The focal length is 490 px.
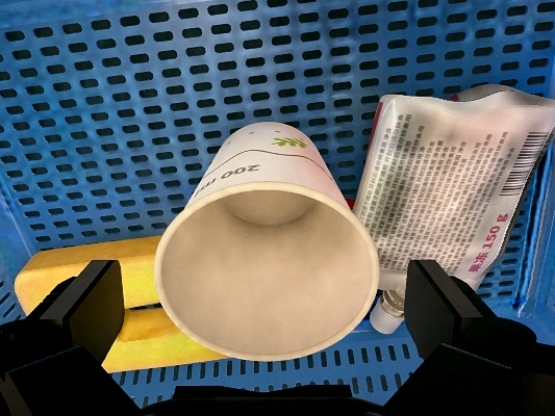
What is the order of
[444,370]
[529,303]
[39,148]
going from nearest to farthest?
[444,370] → [39,148] → [529,303]

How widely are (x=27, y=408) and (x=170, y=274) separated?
95mm

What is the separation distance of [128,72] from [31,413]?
0.16 meters

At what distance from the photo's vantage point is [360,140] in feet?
0.71

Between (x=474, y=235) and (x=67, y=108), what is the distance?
0.19 meters

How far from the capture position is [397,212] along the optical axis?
20.2 cm

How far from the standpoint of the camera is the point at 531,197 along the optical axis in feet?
0.76

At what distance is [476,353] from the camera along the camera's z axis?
93 millimetres

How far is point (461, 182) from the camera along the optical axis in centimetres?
19.9

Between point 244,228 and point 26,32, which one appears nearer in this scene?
point 26,32

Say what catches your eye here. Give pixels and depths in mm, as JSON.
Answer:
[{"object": "white paper cup", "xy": [281, 284], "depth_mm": 202}]

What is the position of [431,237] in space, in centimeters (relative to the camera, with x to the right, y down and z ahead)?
(6.8, 1.3, 21.4)

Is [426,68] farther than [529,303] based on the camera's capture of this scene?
No

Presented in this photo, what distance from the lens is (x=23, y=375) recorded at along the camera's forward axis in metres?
0.08

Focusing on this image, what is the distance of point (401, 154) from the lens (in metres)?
0.19

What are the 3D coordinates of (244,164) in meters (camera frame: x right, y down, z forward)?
(-0.011, -0.014, 0.160)

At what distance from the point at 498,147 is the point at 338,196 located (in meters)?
0.08

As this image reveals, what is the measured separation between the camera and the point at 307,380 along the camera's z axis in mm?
256
